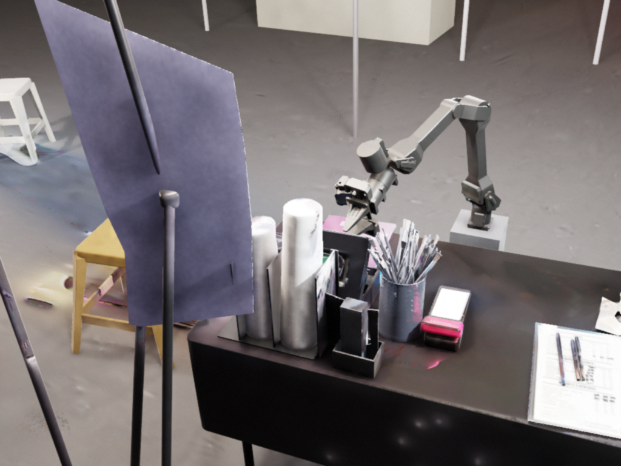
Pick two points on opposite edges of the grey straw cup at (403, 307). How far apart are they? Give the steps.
Actual size ~ 9.9 cm
Opposite edges: (379, 305), (423, 309)
Size in the image = sqrt((423 - 379)**2 + (309 - 305)**2) = 44 px
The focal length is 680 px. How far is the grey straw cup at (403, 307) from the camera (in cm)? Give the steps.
Distance = focal length * actual size / size in the image = 680 * 9.9 / 44 = 153.0 cm
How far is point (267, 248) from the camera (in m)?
1.436
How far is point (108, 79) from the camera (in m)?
1.388
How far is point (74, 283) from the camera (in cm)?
250.8
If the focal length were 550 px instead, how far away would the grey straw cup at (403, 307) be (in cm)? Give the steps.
Distance = focal length * actual size / size in the image = 550 * 9.9 / 44 = 123.8 cm
